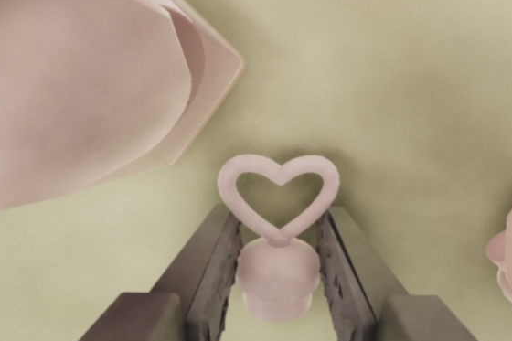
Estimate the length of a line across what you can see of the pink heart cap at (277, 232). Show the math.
Actual size ≈ 3.8 cm
Edge pixels: (276, 321), (278, 164)
Apparent size = sqrt((278 - 276)^2 + (321 - 164)^2) = 157 px
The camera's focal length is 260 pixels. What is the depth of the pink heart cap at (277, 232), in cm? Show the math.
Distance = focal length * actual size / apparent size = 260 * 3.8 / 157 = 6.3 cm
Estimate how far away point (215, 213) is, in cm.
6.5
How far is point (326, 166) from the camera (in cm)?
6.1
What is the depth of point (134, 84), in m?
0.044
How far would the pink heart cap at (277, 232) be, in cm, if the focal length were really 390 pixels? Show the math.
Distance = focal length * actual size / apparent size = 390 * 3.8 / 157 = 9.4 cm
